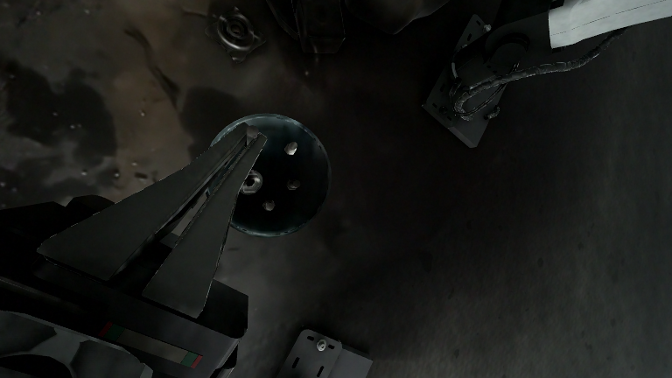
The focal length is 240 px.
Q1. Is it the case that the point at x=254, y=135 lies farther from the camera than the small bearing plate at x=236, y=24?
A1. No

Q2. Between the point at x=186, y=186 and the point at x=185, y=234, what's the distance? (Unit: millimeters) Digits only.
A2. 19

Q3. depth from camera for the point at x=185, y=234
(Unit: millimeters) Digits only.
A3. 89

Q4. Given 40 mm, is the point at x=186, y=186 nearer the camera than that?
A4. No

Q5. Can you tell me which is farther away, the point at x=101, y=229 or the point at x=262, y=156?
A5. point at x=262, y=156

Q6. Give me the range from the camera to the point at x=107, y=228. (Unit: millimeters) Digits only.
A6. 78

Q7. camera to the point at x=105, y=318 distance pls
(Unit: millimeters) Digits only.
A7. 77

